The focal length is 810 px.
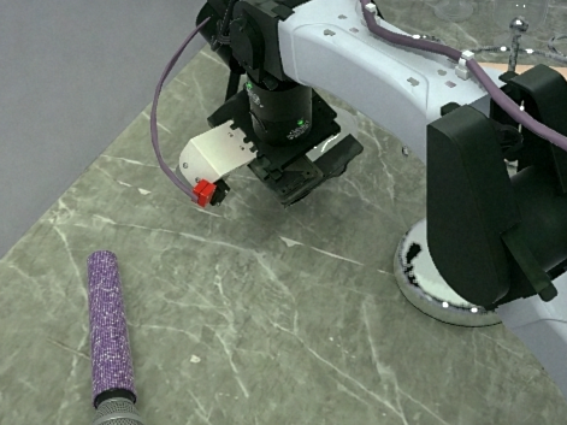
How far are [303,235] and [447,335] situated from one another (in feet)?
0.642

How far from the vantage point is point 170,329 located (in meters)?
0.815

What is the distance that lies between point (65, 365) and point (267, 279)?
22.4cm

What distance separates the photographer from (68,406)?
758mm

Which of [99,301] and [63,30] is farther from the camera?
[63,30]

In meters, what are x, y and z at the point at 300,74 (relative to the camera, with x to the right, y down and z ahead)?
(0.013, -0.104, 0.609)

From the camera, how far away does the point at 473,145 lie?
0.462 m

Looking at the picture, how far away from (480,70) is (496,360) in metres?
0.365

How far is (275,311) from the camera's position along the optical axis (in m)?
0.823

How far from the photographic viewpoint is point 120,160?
1001 mm

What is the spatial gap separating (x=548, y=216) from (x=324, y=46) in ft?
0.633

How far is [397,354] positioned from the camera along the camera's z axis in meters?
0.779

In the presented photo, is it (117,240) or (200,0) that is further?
(200,0)

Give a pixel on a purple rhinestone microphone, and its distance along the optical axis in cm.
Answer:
(106, 296), 80.0 cm

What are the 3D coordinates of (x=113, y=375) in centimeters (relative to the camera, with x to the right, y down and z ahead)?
(-15.4, 14.8, 72.7)

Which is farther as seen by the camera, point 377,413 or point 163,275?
point 163,275

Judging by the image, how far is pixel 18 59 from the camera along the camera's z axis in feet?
2.744

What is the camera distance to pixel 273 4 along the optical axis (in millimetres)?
610
